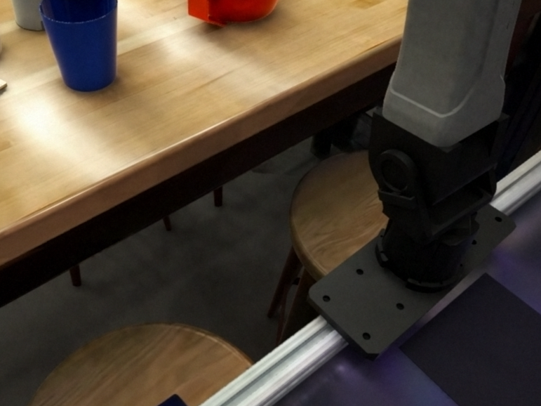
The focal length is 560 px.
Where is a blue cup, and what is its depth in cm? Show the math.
Pixel: (85, 38)
Opposite edges: (48, 39), (117, 39)
Span in pixels = 117 - 48 = 69 px
Physical span ≈ 7.2 cm
Distance from the camera = focal length × physical span / span in pixels = 560 × 7.2 / 69 = 58.4 cm
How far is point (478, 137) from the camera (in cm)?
39.0
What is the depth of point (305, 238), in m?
0.87
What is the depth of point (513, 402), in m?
0.41
